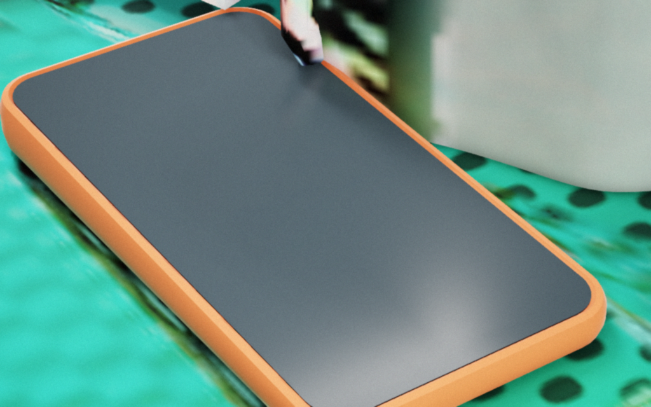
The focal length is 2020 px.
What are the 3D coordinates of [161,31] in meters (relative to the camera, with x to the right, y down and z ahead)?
(-0.042, -0.044, 0.512)

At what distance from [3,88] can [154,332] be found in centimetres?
10.9

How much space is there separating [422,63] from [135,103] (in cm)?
7.0

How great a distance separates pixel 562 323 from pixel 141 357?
90 mm

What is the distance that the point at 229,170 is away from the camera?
0.465 meters

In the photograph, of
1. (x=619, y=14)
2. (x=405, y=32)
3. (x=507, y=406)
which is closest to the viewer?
(x=507, y=406)

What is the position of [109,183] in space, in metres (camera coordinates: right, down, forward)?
(-0.049, -0.005, 0.460)

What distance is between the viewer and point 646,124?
466 millimetres

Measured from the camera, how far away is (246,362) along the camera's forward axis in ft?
1.357

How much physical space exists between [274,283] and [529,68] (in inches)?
3.33

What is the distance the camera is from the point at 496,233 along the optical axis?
44.8cm

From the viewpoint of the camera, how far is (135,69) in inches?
19.60

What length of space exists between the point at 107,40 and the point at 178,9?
0.026 m

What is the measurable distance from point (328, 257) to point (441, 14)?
7.1cm

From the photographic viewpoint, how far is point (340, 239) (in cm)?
44.5

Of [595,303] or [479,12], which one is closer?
[595,303]

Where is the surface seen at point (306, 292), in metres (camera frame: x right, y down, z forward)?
(-0.004, 0.019, 0.430)

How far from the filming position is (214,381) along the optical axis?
0.423 metres

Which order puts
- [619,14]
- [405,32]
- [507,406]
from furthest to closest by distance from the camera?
1. [405,32]
2. [619,14]
3. [507,406]

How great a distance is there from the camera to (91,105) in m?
0.485

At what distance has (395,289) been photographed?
1.416 feet

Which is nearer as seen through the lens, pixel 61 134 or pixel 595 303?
pixel 595 303

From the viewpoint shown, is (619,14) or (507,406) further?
(619,14)
